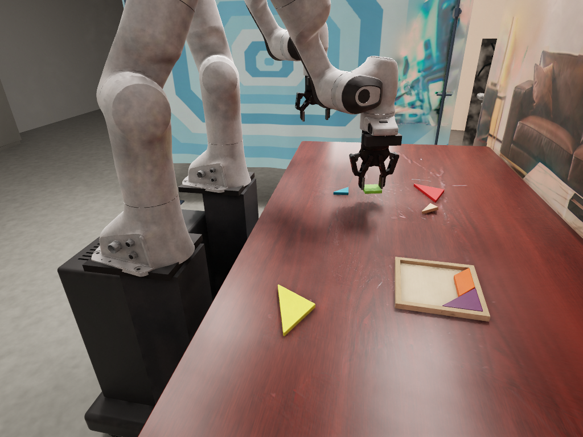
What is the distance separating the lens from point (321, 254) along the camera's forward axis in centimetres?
85.4

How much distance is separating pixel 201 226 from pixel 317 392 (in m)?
0.812

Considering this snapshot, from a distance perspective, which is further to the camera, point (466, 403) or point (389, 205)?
point (389, 205)

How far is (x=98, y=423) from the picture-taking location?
3.795ft

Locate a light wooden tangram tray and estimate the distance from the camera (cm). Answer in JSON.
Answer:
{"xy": [422, 284], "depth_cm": 73.9}

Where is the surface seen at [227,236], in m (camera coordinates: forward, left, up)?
(1.260, 0.217, -0.061)

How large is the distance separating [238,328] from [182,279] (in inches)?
8.92

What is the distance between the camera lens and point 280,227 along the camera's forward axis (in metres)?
0.969

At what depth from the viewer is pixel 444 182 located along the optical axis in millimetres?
1222

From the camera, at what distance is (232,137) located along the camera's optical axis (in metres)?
1.128

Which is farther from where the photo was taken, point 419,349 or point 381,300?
point 381,300

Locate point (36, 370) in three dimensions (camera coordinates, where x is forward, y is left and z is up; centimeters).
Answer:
(149.3, 102.1, -60.8)

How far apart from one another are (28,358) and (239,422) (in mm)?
1505

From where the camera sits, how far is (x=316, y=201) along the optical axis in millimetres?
1113

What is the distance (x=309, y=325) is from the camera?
65.1 cm

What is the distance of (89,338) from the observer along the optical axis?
3.565 ft

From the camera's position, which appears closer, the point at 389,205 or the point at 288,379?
the point at 288,379

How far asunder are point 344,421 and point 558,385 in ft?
1.042
